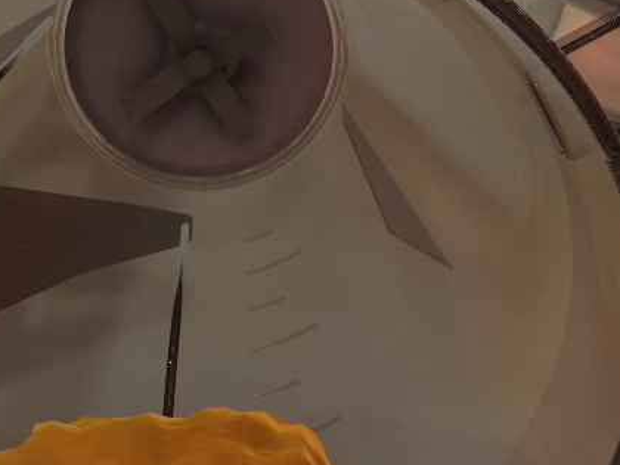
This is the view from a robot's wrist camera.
In this picture, how far from the camera is point (183, 127)? Approximately 310mm
What's the depth of point (281, 111) in this frame? Approximately 310mm
Is it more than 140mm from the camera to point (191, 19)? (Y/N) Y
Can you estimate how far point (102, 98) is from point (183, 127)? Approximately 26mm
At what distance from the camera does point (192, 86) appear? Approximately 299mm
Measure how far point (281, 111) and point (192, 86) are from each other. Approximately 29mm
